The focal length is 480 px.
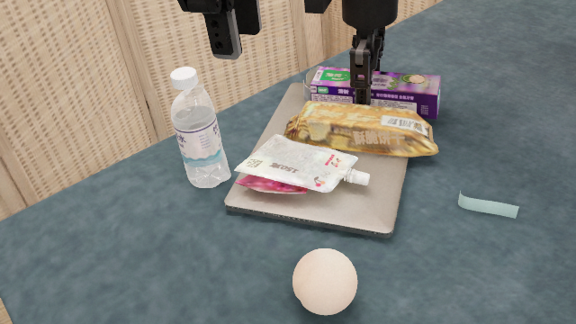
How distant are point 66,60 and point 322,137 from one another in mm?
705

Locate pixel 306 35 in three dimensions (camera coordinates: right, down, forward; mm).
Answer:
(59, -405, 1549)

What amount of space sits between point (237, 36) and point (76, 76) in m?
0.891

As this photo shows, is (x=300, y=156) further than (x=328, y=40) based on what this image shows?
No

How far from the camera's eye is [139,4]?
4.111 ft

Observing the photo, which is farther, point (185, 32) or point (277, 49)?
point (277, 49)

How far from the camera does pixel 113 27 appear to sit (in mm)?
1230

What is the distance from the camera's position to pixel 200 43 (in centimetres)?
138.5

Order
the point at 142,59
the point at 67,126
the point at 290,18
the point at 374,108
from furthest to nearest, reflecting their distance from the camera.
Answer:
the point at 290,18 → the point at 142,59 → the point at 67,126 → the point at 374,108

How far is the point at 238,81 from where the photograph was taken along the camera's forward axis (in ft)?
4.953

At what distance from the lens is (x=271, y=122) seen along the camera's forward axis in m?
0.727

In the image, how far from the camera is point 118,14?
1.238 metres

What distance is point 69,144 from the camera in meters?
1.108

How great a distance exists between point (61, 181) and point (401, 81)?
0.798 metres

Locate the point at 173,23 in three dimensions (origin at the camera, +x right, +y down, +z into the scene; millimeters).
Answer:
(-313, -377, 1319)

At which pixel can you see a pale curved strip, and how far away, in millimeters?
[488, 205], 564 millimeters

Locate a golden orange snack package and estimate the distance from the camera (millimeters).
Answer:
(381,130), 628 millimeters

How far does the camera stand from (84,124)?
3.778ft

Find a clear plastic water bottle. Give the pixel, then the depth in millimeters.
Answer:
(192,141), 594 millimeters

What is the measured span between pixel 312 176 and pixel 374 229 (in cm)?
9.6
